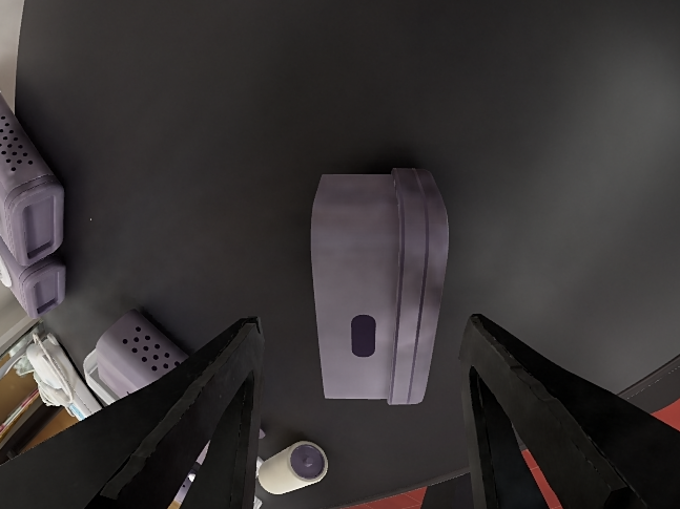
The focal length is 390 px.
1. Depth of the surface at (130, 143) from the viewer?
166 millimeters
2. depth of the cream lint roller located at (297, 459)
225 millimeters
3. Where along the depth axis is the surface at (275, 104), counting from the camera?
127 millimeters
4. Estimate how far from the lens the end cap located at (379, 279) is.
92 millimeters
